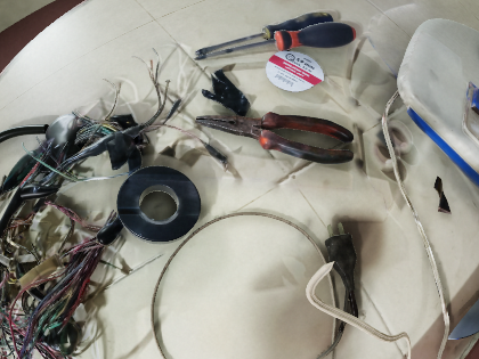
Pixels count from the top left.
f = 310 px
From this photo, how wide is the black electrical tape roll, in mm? 75
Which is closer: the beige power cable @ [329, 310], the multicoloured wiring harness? beige power cable
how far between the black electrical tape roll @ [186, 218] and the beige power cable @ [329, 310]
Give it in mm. 153
